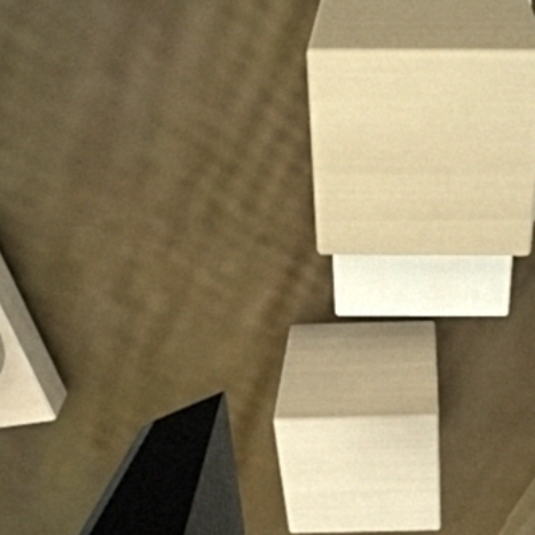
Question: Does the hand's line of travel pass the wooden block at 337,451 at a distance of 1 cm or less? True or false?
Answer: false

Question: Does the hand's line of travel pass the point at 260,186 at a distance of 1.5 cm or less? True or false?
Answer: false

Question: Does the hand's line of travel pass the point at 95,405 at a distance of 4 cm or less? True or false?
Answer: false

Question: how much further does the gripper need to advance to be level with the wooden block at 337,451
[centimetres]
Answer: 2.4 cm

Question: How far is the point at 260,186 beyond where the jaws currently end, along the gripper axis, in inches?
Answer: 2.1 in

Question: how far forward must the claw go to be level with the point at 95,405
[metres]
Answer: 0.052 m

